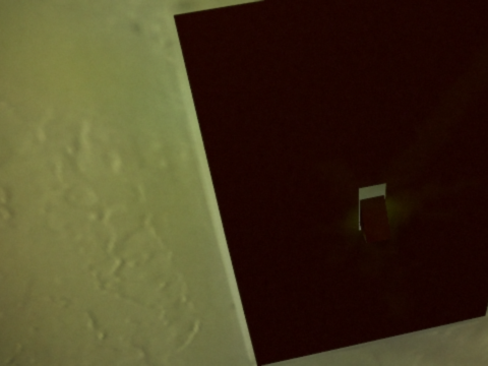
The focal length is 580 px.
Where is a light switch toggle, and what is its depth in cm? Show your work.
Pixel: (380, 230)
Opposite edges: (370, 197), (377, 240)
Apparent size = √((377 − 370)² + (240 − 197)²) = 44 px
Physical size ≈ 1.2 cm
Distance from the camera = focal length × physical size ÷ apparent size = 580 × 1.2 ÷ 44 = 15.8 cm
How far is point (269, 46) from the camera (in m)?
0.114
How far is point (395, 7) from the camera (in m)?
0.114
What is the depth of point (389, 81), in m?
0.126
